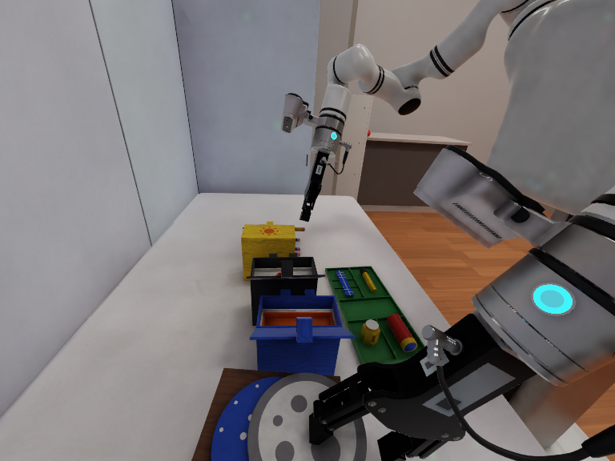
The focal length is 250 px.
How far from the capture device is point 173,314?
0.42 m

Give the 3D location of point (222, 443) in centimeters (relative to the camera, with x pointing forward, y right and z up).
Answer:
(18.8, -6.4, -16.0)

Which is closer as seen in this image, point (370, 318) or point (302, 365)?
point (302, 365)

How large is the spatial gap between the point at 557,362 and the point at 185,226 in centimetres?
74.7

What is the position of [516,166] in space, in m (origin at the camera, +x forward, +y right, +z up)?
(0.388, 0.324, 0.098)

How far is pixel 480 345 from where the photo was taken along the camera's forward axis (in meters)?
0.14

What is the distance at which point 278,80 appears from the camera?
0.82 metres

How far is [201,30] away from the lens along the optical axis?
74.2 cm

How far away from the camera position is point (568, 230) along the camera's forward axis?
127 mm

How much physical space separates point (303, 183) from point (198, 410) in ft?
2.66

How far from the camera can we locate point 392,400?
157 mm

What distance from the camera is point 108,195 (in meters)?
0.45

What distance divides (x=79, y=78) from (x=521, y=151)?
68.5cm

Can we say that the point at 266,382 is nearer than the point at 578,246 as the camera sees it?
No

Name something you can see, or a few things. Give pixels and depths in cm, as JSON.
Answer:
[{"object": "blue box", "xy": [283, 333], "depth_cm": 25.4}, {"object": "red cylinder", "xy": [403, 340], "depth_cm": 37.8}, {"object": "blue disc", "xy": [235, 428], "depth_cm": 19.7}]

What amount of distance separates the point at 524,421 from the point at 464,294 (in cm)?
125.8

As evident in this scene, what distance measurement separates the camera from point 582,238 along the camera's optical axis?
118mm

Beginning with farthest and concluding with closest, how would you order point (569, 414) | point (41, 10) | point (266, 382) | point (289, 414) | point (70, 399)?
point (569, 414)
point (41, 10)
point (70, 399)
point (266, 382)
point (289, 414)
